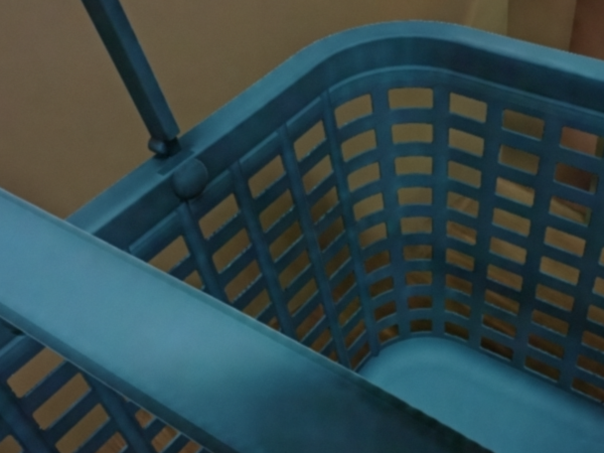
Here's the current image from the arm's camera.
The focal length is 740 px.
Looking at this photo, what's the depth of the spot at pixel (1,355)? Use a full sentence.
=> Seen from the camera, the spot at pixel (1,355) lies at a depth of 30.3 centimeters.
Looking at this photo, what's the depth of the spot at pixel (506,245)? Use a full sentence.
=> Seen from the camera, the spot at pixel (506,245) lies at a depth of 65.8 centimeters.
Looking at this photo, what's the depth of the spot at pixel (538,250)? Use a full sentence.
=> Seen from the camera, the spot at pixel (538,250) lies at a depth of 43.4 centimeters.
